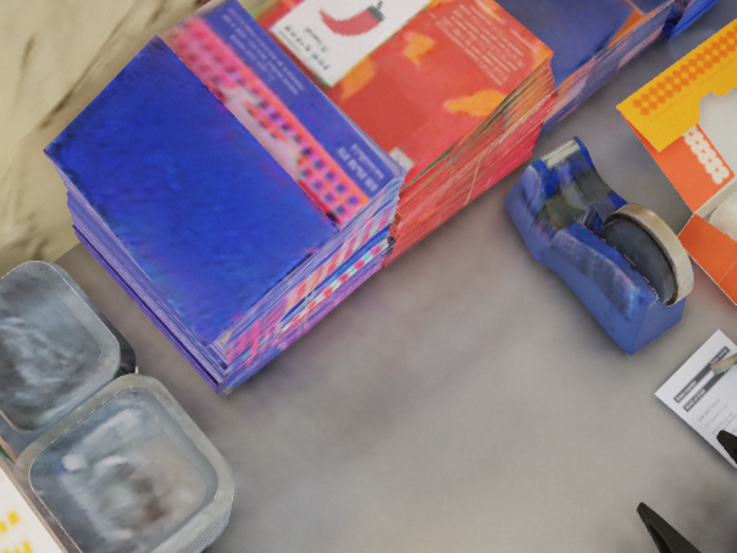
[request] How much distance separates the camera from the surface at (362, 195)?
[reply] 78.0cm
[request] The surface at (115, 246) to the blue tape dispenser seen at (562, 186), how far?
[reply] 34.9cm
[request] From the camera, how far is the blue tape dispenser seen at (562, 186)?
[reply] 96.0cm
